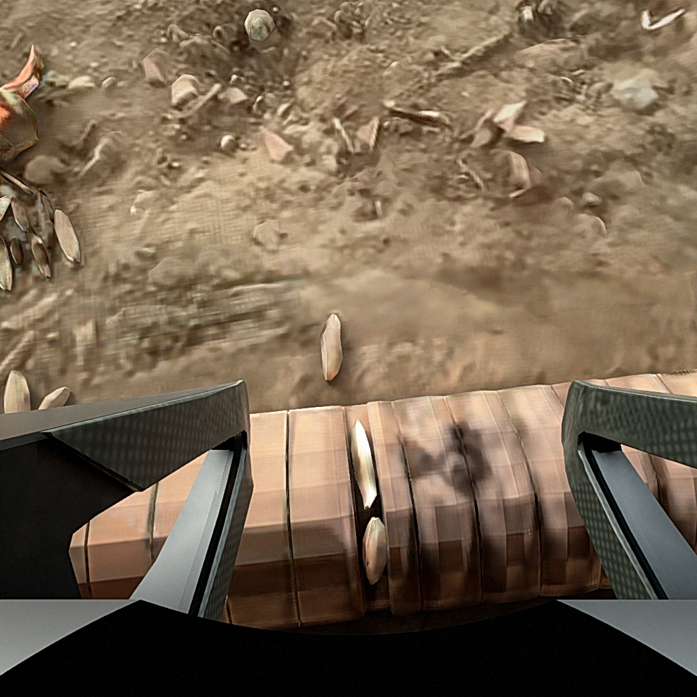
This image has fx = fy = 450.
(1) Tell me the distance between the surface at (563, 576) and the small round stone near (263, 26). Report lengths in m. Just the number.
Solution: 0.263
(2) Need to know if the surface at (644, 588) is further from the camera than the small round stone near (263, 26).
Solution: no
(3) What's the z-distance of the surface at (535, 431) from the camera, in m? Just the number.
Solution: 0.158
